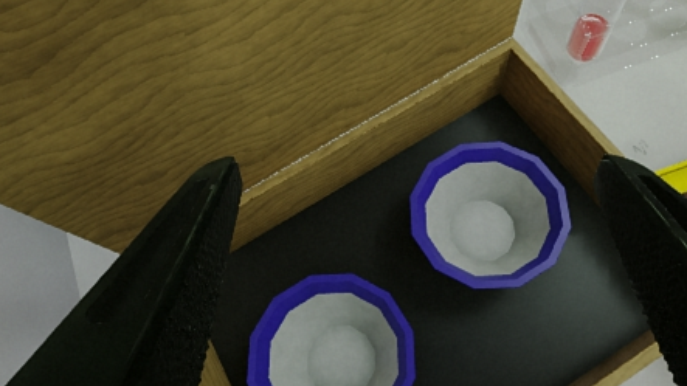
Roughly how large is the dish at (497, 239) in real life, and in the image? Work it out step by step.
Actual span ~ 8.2 cm
Edges: (411, 219), (569, 211)
Span in pixels = sqrt((569 - 411)**2 + (219 - 211)**2) = 158 px
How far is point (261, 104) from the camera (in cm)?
21.3
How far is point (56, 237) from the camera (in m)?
0.395
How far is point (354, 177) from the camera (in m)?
0.311
